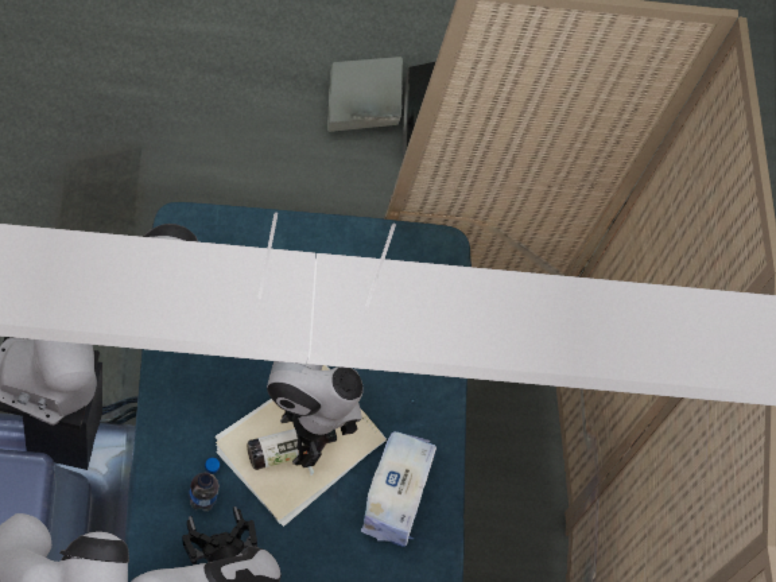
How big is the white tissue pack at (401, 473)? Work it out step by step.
Actual size: about 22.3 cm
Edge pixels: (384, 540), (411, 435)
Size in pixels = sqrt((411 - 384)^2 + (540 - 435)^2) = 108 px
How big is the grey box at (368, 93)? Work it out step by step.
Actual size: about 19.2 cm
Edge pixels: (328, 97), (401, 91)
Size in pixels = sqrt((401 - 328)^2 + (97 - 91)^2) = 73 px
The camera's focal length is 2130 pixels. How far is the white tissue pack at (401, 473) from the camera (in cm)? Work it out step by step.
Distance from the camera = focal length * actual size / size in pixels = 2130 * 22.3 / 108 = 439.8 cm
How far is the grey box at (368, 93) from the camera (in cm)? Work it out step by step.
Distance from the camera = focal length * actual size / size in pixels = 2130 * 19.2 / 73 = 560.2 cm
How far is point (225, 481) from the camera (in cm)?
445.8
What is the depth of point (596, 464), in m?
4.958
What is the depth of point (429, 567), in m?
4.428
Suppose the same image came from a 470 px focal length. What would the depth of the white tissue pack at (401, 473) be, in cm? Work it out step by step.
Distance from the camera = focal length * actual size / size in pixels = 470 * 22.3 / 108 = 97.0 cm
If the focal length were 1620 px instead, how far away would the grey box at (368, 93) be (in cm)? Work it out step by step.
Distance from the camera = focal length * actual size / size in pixels = 1620 * 19.2 / 73 = 426.1 cm
